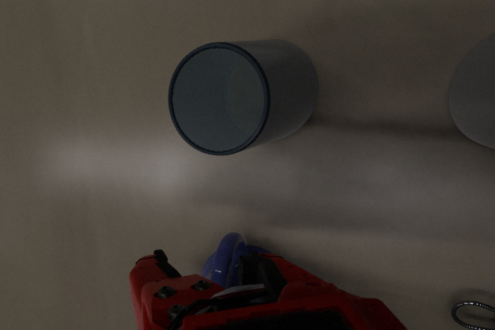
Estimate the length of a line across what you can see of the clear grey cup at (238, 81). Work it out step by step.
Physical span ≈ 3.5 cm
Edges: (226, 41), (259, 145)
Span in the image = √((259 − 226)² + (145 − 41)²) = 109 px
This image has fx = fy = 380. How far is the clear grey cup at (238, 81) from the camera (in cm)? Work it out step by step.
Distance from the camera = focal length × physical span / span in the image = 380 × 3.5 / 109 = 12.2 cm
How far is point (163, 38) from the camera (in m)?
0.193
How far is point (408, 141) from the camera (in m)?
0.165
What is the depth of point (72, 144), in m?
0.240
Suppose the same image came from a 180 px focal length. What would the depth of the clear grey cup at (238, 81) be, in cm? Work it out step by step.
Distance from the camera = focal length × physical span / span in the image = 180 × 3.5 / 109 = 5.8 cm
